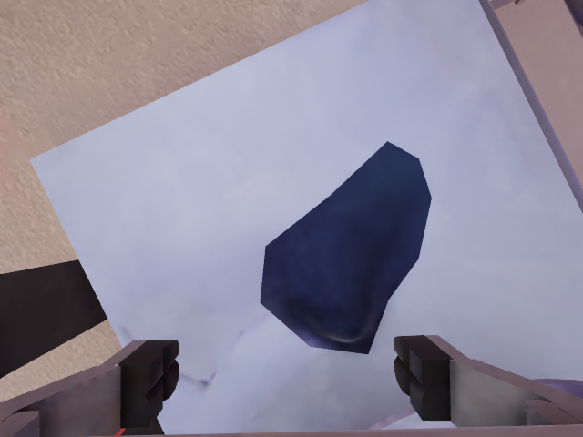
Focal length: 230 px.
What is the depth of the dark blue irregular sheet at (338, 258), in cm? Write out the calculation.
Actual span ≈ 21.3 cm
Edge pixels: (297, 336), (397, 146)
Apparent span = √((397 − 297)² + (336 − 146)²) = 215 px
Depth = focal length × actual span ÷ apparent span = 230 × 21.3 ÷ 215 = 22.8 cm
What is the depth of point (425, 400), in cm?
6.6
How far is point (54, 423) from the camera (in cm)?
5.3
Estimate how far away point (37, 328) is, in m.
0.363
